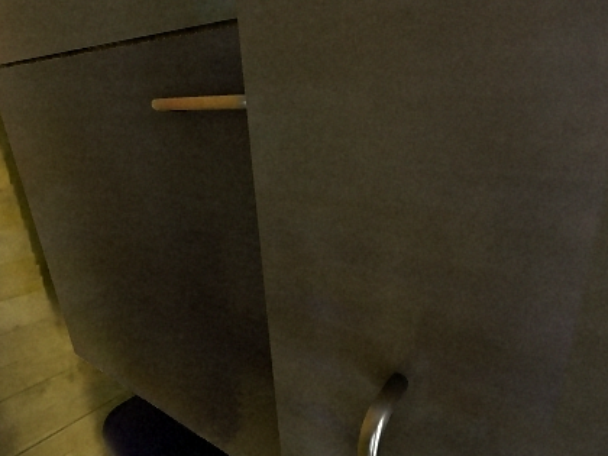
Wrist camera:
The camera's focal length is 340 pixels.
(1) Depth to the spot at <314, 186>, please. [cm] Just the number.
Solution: 13.6
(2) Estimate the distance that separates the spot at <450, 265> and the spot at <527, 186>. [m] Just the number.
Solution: 0.035
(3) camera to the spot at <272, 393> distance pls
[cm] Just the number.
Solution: 33.0
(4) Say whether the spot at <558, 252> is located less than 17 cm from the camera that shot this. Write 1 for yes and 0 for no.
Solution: 1
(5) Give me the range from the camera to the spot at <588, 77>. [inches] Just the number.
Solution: 2.7
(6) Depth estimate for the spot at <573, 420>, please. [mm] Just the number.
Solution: 88
